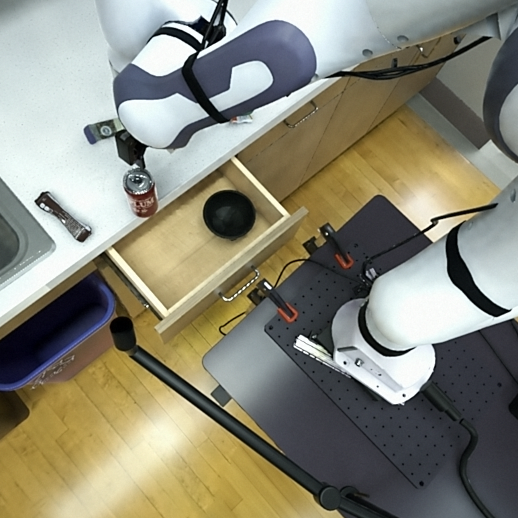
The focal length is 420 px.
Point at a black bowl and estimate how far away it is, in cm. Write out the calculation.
Pixel: (229, 217)
Endpoints: (217, 191), (241, 236)
Size in pixels = √((241 − 217)² + (236 − 191)²) = 51 px
True size ≈ 12.4 cm
Depth = focal length × true size ÷ size in pixels = 420 × 12.4 ÷ 51 = 102.1 cm
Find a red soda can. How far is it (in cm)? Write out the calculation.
Pixel: (140, 179)
Endpoints: (134, 167), (147, 217)
Size in pixels = √((147 − 134)² + (217 − 167)²) = 52 px
True size ≈ 10.4 cm
Depth = focal length × true size ÷ size in pixels = 420 × 10.4 ÷ 52 = 84.0 cm
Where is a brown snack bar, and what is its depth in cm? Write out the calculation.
Pixel: (79, 231)
Endpoints: (39, 195), (87, 237)
Size in pixels = √((87 − 39)² + (237 − 195)²) = 64 px
True size ≈ 12.6 cm
Depth = focal length × true size ÷ size in pixels = 420 × 12.6 ÷ 64 = 82.7 cm
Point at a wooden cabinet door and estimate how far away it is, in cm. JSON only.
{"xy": [336, 136], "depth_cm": 158.9}
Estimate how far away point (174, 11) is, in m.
0.456
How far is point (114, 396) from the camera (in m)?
1.573
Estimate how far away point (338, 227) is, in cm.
186.4
